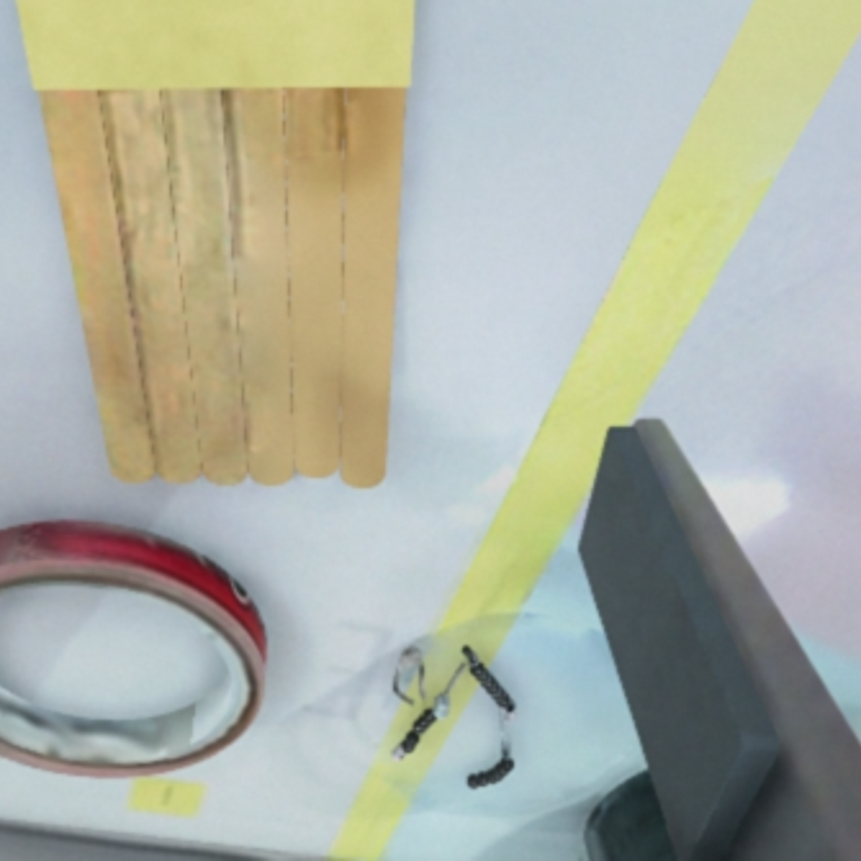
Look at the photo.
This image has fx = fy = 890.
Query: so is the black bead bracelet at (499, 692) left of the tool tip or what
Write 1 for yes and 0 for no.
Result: 0
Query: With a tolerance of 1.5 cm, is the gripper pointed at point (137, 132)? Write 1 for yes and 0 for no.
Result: 0
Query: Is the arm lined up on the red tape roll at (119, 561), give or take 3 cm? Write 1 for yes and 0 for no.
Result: 0
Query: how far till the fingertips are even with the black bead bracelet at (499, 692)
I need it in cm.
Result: approximately 5.6 cm
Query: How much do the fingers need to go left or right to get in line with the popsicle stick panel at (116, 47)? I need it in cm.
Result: left 2.6 cm
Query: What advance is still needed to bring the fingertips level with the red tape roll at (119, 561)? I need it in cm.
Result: approximately 4.8 cm
